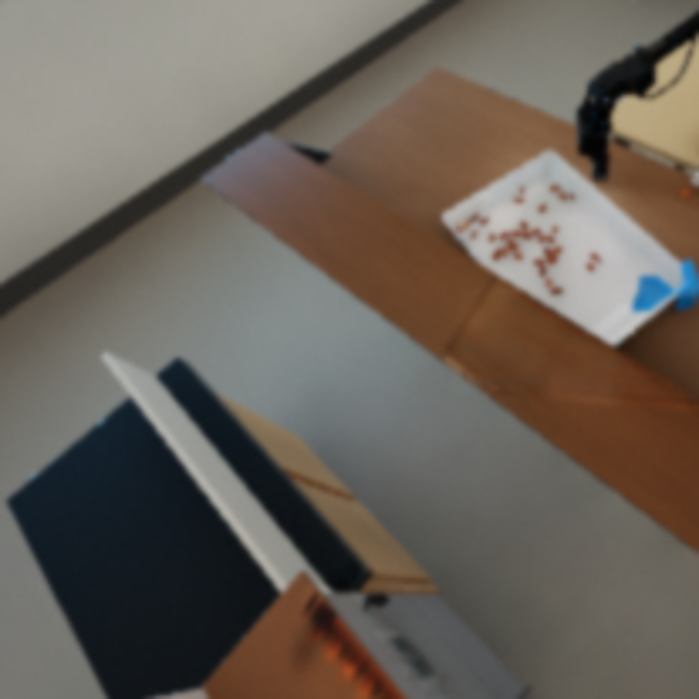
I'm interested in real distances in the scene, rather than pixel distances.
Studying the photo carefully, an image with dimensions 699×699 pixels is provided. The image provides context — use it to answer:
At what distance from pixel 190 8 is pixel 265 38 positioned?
0.926ft

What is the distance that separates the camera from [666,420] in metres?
0.507

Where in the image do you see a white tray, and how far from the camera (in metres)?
(606, 298), 0.705 metres

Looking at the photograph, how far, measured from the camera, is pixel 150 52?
2012 mm

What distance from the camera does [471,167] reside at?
36.48 inches

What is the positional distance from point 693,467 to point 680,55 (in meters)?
0.967

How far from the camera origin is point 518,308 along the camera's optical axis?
0.639 metres

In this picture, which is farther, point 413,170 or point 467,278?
point 413,170

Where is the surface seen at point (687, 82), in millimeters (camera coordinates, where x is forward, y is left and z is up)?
(841, -705, 568)

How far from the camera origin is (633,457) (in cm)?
51.2

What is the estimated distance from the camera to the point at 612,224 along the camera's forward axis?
2.419 ft

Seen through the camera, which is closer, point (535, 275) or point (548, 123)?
point (535, 275)

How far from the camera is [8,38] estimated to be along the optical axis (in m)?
1.836

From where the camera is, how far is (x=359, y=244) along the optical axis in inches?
31.07

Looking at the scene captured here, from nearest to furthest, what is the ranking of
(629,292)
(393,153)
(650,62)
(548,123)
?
1. (650,62)
2. (629,292)
3. (548,123)
4. (393,153)

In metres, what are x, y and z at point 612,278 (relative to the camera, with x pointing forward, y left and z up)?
(0.712, -0.403, 0.098)

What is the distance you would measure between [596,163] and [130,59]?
188.3 centimetres

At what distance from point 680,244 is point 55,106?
6.770 ft
